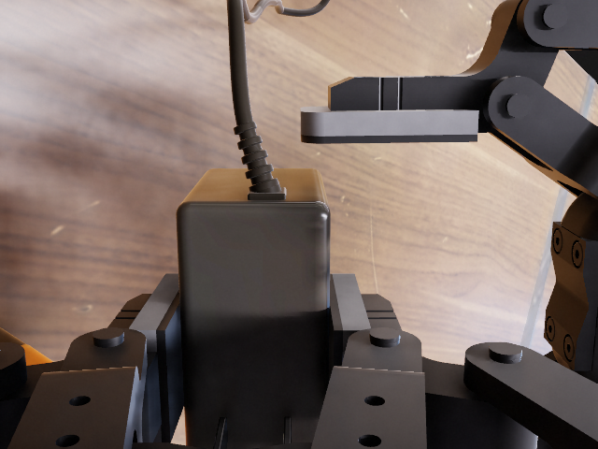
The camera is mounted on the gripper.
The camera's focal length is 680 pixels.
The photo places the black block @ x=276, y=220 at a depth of 12.5 cm.
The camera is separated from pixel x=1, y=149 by 24.2 cm.
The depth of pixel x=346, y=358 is 10.5 cm.
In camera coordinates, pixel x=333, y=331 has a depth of 12.1 cm.
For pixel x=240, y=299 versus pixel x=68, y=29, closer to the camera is pixel x=240, y=299.
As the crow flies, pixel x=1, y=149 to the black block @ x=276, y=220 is 15.8 cm.
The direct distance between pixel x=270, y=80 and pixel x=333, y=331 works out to 22.6 cm.
